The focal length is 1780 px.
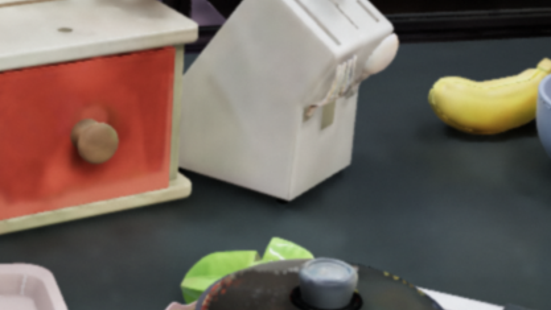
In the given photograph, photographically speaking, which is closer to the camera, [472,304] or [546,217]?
[472,304]

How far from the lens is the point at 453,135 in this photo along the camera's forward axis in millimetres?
1193

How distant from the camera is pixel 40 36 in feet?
3.242

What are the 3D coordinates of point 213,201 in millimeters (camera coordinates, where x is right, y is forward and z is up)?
(-37, 1066, -28)

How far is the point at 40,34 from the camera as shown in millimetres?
990

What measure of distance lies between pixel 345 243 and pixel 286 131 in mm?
76

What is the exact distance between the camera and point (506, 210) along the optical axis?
108.4 centimetres

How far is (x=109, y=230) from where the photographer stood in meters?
1.019

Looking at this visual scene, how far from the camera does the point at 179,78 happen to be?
3.412 feet

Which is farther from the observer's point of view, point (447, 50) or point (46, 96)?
point (447, 50)

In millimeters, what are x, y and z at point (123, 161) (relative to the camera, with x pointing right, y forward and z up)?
(-88, 1027, -4)

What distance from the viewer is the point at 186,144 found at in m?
1.087

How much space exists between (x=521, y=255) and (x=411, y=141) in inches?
6.79

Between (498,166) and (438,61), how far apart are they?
199 millimetres

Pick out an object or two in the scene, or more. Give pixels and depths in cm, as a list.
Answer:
- wooden box (61, 70): 98.1 cm

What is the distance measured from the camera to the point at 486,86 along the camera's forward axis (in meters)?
1.185

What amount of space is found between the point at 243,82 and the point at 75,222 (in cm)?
12.9

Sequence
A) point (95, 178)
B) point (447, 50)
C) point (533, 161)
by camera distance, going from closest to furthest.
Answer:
point (95, 178)
point (533, 161)
point (447, 50)
